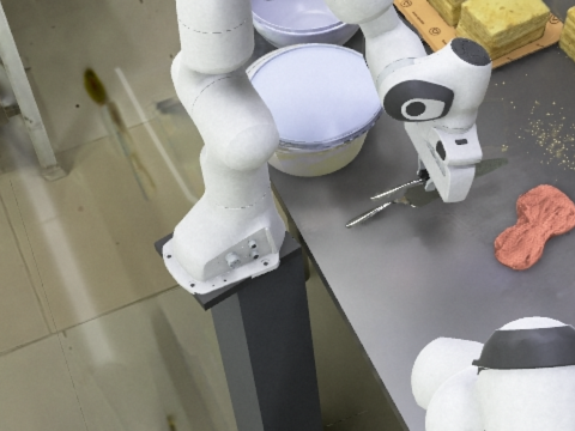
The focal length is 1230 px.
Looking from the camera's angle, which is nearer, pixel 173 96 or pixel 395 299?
pixel 395 299

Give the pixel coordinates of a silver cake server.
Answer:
(419, 196)

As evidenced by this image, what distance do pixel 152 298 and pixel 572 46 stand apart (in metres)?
1.304

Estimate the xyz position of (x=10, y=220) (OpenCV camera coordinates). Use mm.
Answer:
(-768, 15, 3399)

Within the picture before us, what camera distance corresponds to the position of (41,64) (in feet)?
12.273

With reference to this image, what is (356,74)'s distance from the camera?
90.09 inches

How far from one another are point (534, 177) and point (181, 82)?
71.0cm

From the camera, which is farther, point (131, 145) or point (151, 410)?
point (131, 145)

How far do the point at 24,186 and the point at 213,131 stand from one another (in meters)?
1.722

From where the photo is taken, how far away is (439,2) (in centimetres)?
252.7

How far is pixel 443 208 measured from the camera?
2.225 metres

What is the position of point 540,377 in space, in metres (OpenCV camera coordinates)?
(0.244, 0.156, 1.195)

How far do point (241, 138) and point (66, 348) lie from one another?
1.423 meters

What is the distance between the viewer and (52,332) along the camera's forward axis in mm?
3145

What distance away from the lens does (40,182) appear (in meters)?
3.482

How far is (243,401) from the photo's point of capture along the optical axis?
101.30 inches

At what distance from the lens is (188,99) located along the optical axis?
1.931 metres

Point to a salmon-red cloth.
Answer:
[537, 211]

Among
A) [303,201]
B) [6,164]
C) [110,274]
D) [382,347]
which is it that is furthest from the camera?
[6,164]
